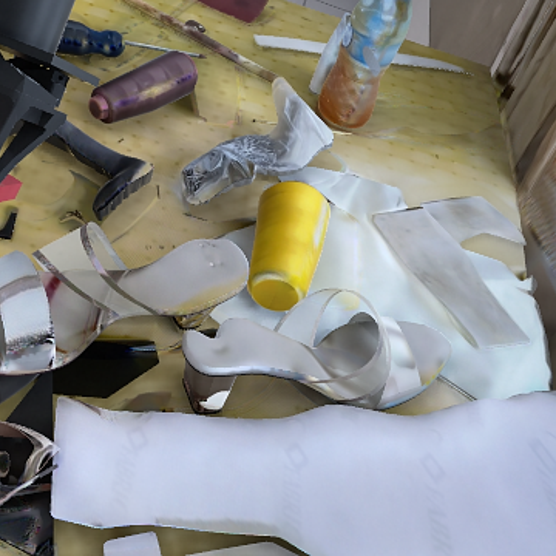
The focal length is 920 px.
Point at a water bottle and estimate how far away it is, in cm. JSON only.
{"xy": [383, 23], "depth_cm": 96.5}
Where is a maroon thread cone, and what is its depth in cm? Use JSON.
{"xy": [164, 70], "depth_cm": 96.4}
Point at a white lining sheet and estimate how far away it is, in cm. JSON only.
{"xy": [445, 467], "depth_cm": 73.6}
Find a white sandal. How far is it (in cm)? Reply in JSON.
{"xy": [403, 369], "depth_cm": 78.1}
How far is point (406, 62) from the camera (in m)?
1.19
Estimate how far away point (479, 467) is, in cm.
74.5
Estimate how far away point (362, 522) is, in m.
0.68
